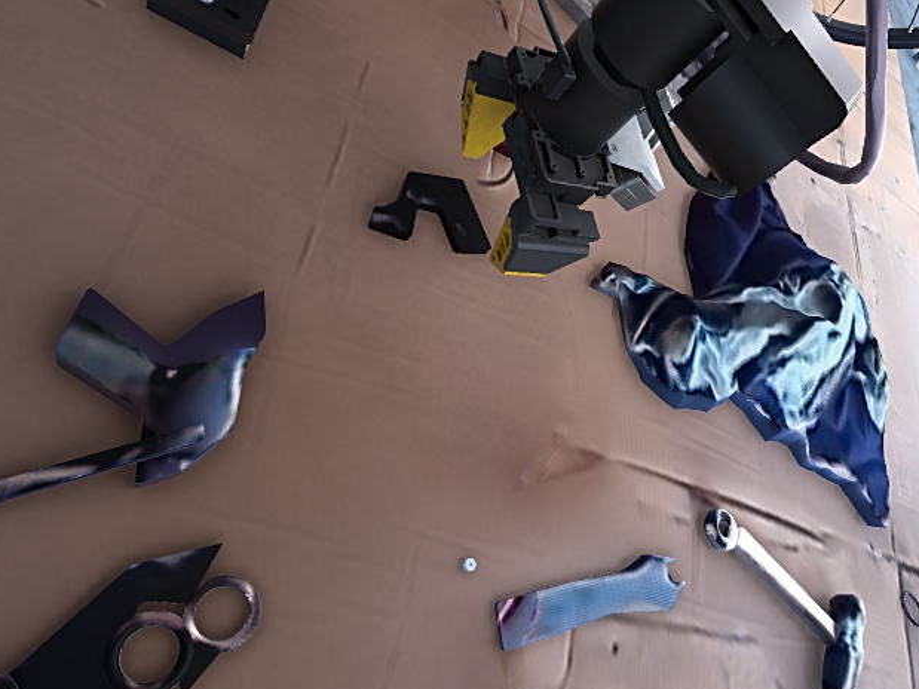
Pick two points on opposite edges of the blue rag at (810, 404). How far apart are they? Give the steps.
True span ≈ 33.0 cm
Endpoints: (684, 257), (889, 497)
Apparent span = √((889 − 684)² + (497 − 257)²) = 316 px
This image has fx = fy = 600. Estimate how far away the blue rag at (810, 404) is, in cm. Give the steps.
Depth = focal length × true span / apparent span = 600 × 33.0 / 316 = 62.7 cm
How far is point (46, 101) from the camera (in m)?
0.346
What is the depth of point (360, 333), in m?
0.403
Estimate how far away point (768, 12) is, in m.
0.264
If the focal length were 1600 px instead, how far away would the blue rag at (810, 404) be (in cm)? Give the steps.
Depth = focal length × true span / apparent span = 1600 × 33.0 / 316 = 167.1 cm
